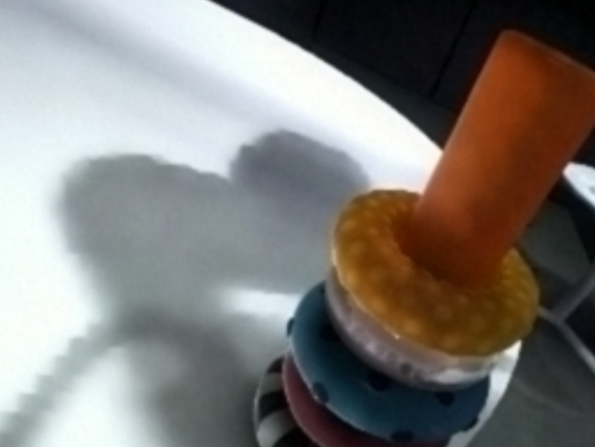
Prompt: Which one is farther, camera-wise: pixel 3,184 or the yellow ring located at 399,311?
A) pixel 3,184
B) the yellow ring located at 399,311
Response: A

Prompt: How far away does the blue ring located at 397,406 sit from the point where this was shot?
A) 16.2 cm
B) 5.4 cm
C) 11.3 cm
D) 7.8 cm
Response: A

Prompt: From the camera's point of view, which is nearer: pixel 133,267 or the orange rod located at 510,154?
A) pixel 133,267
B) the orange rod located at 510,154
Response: B

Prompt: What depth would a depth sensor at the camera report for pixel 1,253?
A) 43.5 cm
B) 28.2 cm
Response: B

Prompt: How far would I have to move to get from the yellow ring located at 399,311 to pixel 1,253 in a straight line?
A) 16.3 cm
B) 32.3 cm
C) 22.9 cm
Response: C

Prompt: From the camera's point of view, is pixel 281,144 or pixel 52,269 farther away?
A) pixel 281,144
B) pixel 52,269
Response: A

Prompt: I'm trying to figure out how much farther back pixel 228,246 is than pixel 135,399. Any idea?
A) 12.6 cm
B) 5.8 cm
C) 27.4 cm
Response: A

